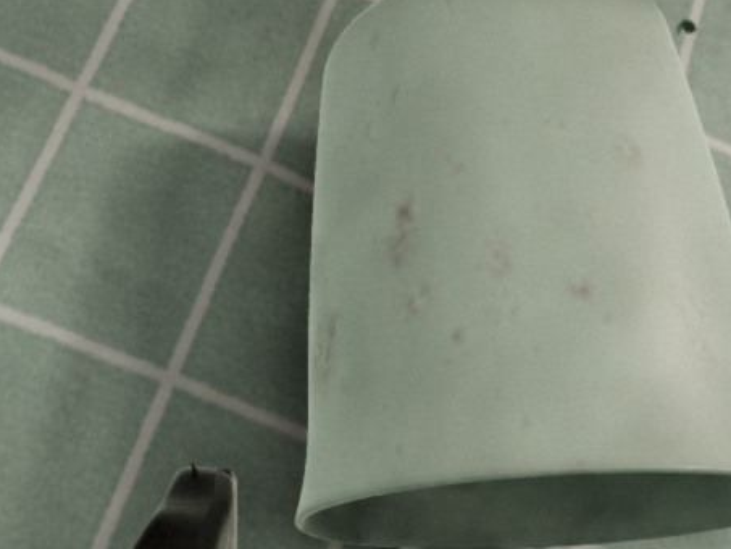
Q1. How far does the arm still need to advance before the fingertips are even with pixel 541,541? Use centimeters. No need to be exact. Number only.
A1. 6

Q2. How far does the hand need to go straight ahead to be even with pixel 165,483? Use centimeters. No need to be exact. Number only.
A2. 6

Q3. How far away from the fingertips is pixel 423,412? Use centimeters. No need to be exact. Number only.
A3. 3

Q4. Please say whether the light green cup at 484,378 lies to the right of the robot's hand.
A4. no

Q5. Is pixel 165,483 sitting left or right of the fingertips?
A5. left

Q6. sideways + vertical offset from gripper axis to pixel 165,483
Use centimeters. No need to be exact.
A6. left: 6, then down: 3

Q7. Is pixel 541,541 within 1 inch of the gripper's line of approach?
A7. no

